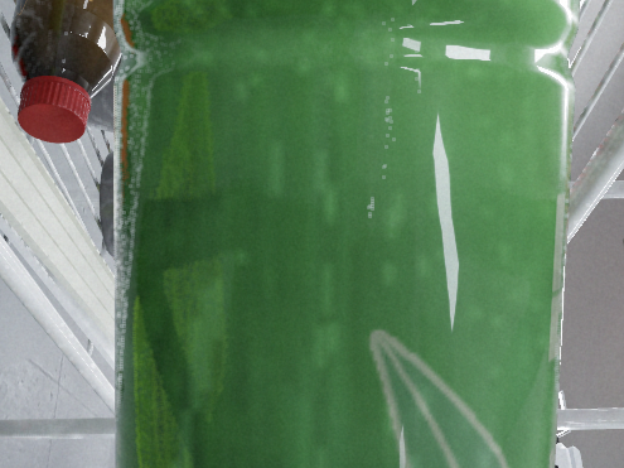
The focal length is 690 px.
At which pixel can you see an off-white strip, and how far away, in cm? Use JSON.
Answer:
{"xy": [11, 186], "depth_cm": 31.5}

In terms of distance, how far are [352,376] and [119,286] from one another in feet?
0.103

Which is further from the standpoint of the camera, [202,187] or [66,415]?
[66,415]

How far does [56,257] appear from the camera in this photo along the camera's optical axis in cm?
38.0

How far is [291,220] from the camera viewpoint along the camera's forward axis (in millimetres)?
64

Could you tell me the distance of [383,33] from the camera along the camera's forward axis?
0.063 m

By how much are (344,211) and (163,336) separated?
24mm

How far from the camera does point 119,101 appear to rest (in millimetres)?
78

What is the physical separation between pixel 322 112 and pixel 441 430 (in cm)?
3.3

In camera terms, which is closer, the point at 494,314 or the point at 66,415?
the point at 494,314

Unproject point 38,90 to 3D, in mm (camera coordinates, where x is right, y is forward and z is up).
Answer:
(-124, 305, 65)

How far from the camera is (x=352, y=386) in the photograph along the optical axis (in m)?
0.066

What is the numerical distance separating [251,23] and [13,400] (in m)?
1.347

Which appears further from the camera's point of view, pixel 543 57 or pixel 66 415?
pixel 66 415

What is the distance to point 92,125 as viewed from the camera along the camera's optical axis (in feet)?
1.418

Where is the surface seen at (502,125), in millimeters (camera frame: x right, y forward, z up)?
(18, 67, 10)

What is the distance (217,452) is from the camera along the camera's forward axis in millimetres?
69

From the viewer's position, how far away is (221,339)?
0.068 m
